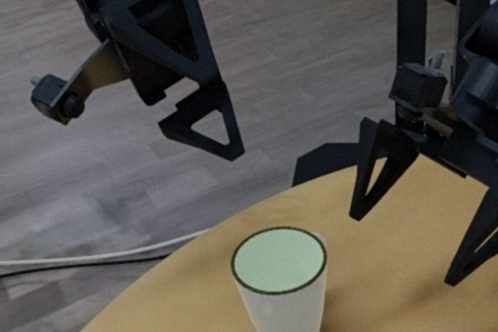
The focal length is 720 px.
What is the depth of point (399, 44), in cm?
113.4
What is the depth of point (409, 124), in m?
1.24
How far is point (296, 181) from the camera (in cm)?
159.1
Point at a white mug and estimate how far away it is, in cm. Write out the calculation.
Pixel: (271, 285)
Edge pixels: (237, 287), (324, 291)
Span in the image = √((324 − 237)² + (291 − 287)²) = 87 px
True span ≈ 7.1 cm
Depth = focal length × true span ÷ span in the image = 720 × 7.1 ÷ 87 = 58.8 cm
